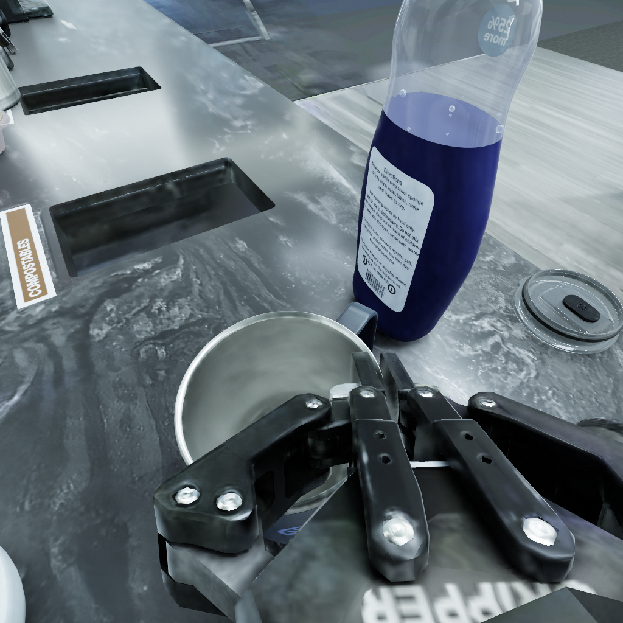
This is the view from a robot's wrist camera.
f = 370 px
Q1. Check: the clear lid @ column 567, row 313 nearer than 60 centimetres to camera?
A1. yes

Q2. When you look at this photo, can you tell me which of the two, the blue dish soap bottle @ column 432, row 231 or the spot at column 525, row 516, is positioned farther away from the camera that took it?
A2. The farther one is the blue dish soap bottle @ column 432, row 231.

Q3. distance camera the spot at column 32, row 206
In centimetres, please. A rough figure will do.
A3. 45 centimetres from the camera.

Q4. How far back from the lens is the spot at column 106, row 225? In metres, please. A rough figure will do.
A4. Approximately 0.61 metres.

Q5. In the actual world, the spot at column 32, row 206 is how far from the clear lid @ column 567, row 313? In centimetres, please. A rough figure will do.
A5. I'd say 59 centimetres.

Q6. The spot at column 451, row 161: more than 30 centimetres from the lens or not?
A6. no

